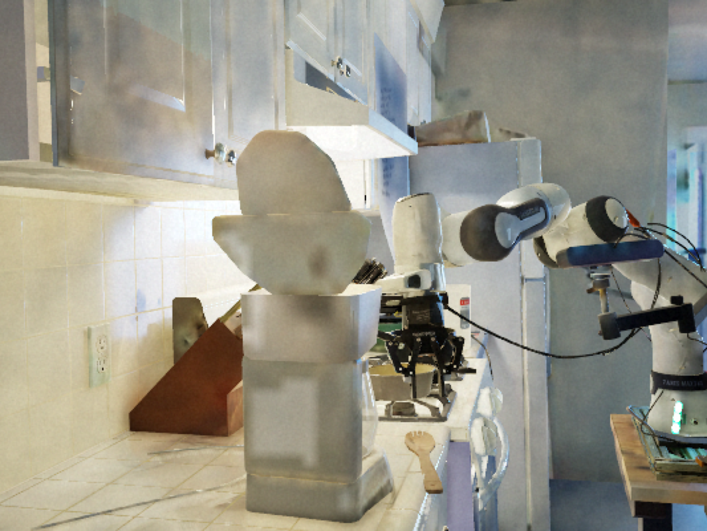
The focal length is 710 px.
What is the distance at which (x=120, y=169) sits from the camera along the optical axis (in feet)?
2.703

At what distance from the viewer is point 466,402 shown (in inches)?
61.93

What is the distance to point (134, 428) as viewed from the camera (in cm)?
138.7

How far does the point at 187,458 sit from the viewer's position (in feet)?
3.988

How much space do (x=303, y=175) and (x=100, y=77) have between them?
0.250 m

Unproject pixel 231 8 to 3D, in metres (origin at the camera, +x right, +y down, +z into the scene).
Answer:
(-0.198, -0.417, 1.153)

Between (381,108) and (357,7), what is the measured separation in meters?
0.371

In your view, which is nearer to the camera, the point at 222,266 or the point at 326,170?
the point at 326,170

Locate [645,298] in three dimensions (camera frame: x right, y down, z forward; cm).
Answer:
(70.1, 7.8, 171.0)

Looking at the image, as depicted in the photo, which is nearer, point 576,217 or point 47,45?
point 47,45

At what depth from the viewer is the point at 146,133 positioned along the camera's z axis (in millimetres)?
875

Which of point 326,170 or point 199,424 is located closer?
point 326,170

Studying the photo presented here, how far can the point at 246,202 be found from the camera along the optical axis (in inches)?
35.21

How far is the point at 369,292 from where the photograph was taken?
0.975 m

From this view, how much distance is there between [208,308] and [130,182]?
55.0cm

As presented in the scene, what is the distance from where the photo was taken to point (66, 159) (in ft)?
2.388

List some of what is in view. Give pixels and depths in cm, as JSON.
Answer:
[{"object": "burner grate", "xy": [449, 390], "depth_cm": 167.5}, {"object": "wooden cooking fork", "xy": [423, 454], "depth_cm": 120.6}]

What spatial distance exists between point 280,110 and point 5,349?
65.5cm
